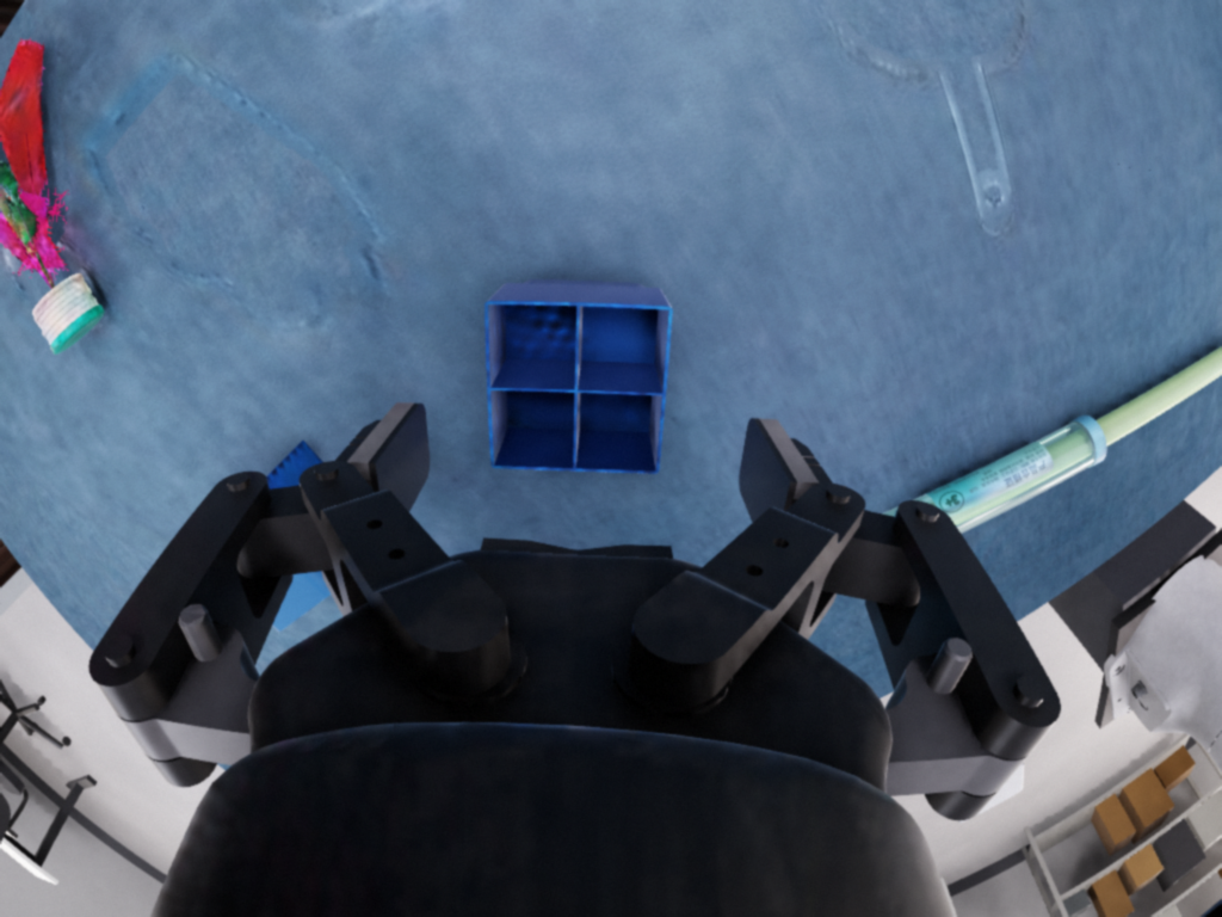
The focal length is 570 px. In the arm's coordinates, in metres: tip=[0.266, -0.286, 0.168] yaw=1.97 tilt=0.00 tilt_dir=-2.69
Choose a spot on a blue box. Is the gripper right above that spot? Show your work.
Blue box: at (571, 350)
Where the gripper would land: (591, 349)
Error right in the image ~ -0.008 m
Error up in the image ~ -0.001 m
Image right, in the arm's axes = (cos(yaw), sin(yaw)) = (cos(1.97), sin(1.97)) = (-0.389, 0.921)
Image up, in the arm's axes = (-sin(yaw), cos(yaw)) = (-0.921, -0.389)
Move = error right * image right + error up * image up = -0.008 * (-0.389, 0.921) + (-0.001) * (-0.921, -0.389) = (0.004, -0.007) m
Target = tip + move = (0.266, -0.286) + (0.004, -0.007) = (0.270, -0.293) m
Distance to move = sqrt(0.004**2 + (-0.007)**2) = 0.008 m
Lined up (within 0.02 m)? 0.008 < 0.02, so yes
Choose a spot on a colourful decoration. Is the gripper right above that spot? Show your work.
Colourful decoration: at (24, 235)
Where the gripper would land: (591, 349)
Error right in the image ~ -0.261 m
Error up in the image ~ 0.074 m
Image right, in the arm's axes = (cos(yaw), sin(yaw)) = (cos(1.97), sin(1.97)) = (-0.389, 0.921)
Image up, in the arm's axes = (-sin(yaw), cos(yaw)) = (-0.921, -0.389)
Move = error right * image right + error up * image up = -0.261 * (-0.389, 0.921) + 0.074 * (-0.921, -0.389) = (0.033, -0.269) m
Target = tip + move = (0.266, -0.286) + (0.033, -0.269) = (0.299, -0.555) m
Distance to move = sqrt(0.033**2 + (-0.269)**2) = 0.271 m
Lined up (within 0.02 m)? 0.271 >= 0.02, so no
